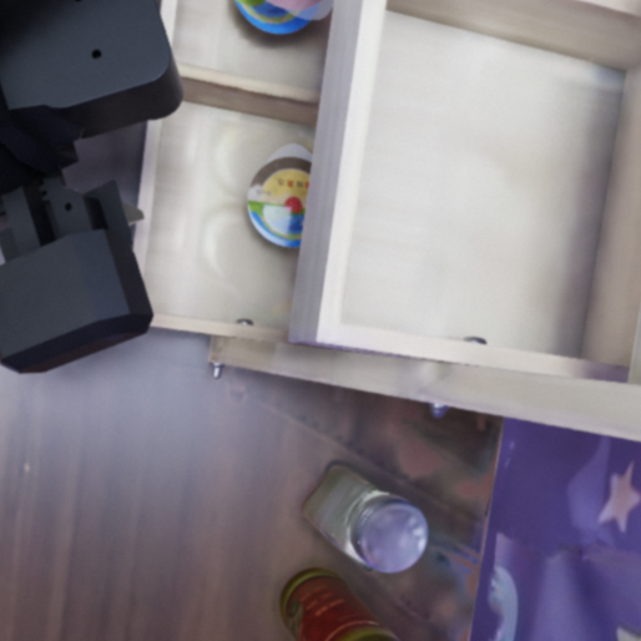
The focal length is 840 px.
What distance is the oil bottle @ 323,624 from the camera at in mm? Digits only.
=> 430
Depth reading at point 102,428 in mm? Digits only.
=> 493
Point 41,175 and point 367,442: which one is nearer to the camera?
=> point 41,175
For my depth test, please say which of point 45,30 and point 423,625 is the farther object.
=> point 423,625
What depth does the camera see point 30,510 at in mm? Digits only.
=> 482
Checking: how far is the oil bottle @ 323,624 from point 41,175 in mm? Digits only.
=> 260
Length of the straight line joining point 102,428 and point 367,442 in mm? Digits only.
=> 163
